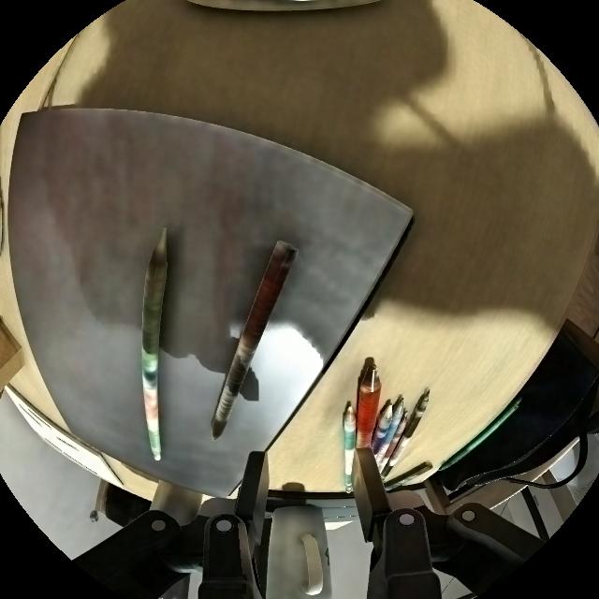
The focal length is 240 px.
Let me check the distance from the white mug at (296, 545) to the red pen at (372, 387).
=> ~265 mm
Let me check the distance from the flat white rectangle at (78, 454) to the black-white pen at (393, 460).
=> ~547 mm
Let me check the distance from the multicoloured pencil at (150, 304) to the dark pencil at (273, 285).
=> ~51 mm
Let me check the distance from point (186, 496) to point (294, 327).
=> ~339 mm
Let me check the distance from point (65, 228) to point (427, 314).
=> ~195 mm
